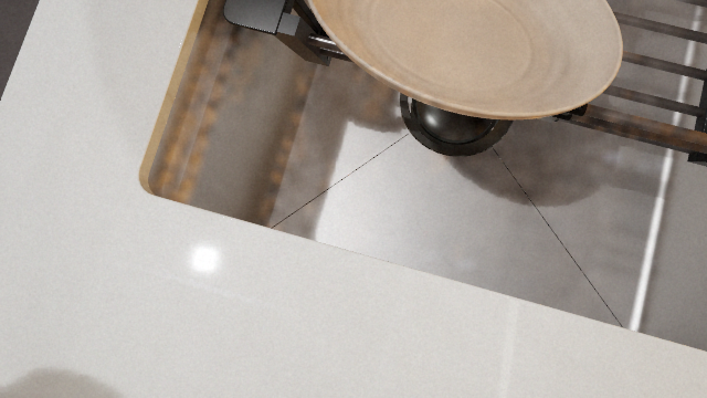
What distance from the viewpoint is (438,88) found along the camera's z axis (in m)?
0.328

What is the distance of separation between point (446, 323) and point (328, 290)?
6.4 cm

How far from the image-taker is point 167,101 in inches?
12.71

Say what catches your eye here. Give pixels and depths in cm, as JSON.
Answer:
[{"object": "dish rack", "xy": [636, 129], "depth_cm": 37.1}]

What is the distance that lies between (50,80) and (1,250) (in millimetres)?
99

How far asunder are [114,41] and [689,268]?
1.498 feet

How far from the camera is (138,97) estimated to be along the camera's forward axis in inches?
12.55

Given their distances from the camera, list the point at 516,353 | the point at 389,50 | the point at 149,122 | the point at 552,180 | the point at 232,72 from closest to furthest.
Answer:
the point at 516,353 < the point at 149,122 < the point at 389,50 < the point at 232,72 < the point at 552,180

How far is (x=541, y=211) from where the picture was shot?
0.536m

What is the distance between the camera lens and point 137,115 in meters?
0.317

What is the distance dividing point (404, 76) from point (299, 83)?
249 millimetres

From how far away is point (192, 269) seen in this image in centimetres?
30.2

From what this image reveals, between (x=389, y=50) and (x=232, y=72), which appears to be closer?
(x=389, y=50)

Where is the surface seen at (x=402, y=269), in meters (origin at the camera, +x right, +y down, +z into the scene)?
(0.026, 0.037, 0.296)

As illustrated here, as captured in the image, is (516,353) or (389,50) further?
(389,50)

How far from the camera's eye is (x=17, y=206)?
312mm

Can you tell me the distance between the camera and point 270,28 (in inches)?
13.55

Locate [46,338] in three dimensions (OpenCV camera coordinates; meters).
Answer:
(-0.163, 0.074, 0.299)
